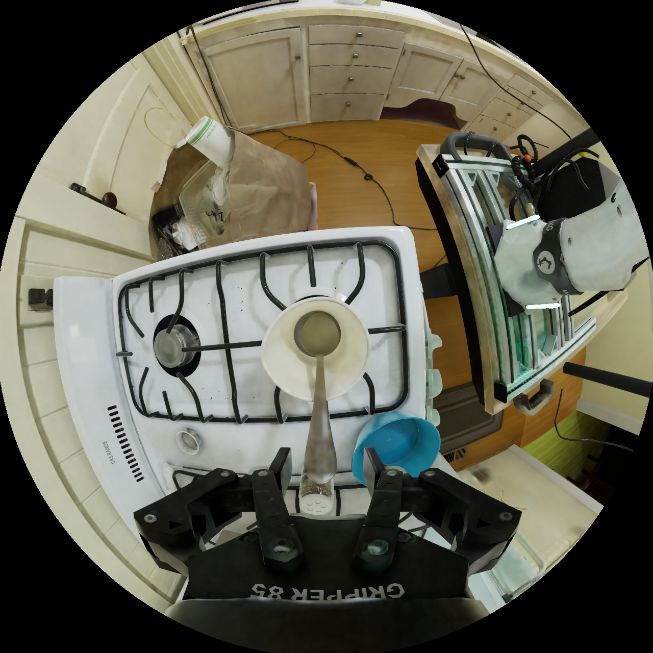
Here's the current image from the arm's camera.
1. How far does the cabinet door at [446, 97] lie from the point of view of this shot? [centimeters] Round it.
about 81 cm
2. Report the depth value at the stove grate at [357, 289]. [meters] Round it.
about 0.25 m
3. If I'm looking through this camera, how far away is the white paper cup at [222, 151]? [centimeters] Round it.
about 30 cm
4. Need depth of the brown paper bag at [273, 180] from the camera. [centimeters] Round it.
about 41 cm
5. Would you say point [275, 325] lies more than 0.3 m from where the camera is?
no
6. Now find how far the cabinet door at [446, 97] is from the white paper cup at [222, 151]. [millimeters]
about 1632 mm
